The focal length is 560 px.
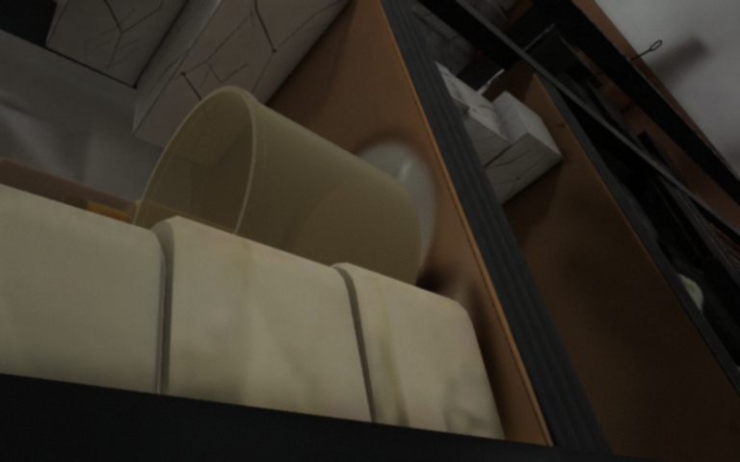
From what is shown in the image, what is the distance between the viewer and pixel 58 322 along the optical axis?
0.144 m

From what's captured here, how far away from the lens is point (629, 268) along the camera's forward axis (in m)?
0.574

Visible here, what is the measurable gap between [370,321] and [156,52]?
1.504ft

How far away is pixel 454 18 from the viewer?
712 millimetres

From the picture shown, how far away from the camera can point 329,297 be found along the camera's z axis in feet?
0.704

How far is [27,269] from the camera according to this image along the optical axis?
14.6 centimetres

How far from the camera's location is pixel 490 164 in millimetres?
657

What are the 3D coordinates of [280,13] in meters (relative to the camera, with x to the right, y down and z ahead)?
(-0.075, -0.182, 0.471)

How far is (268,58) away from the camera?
1.642 ft

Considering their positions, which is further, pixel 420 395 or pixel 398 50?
pixel 398 50

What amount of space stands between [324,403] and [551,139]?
1.917ft

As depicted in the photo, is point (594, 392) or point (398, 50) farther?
point (594, 392)

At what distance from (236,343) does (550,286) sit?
0.524 meters

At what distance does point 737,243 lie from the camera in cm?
132.3

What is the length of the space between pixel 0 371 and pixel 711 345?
21.64 inches

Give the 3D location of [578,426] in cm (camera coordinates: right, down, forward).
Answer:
(9.4, 8.8, 25.3)

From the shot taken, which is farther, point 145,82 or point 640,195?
point 640,195
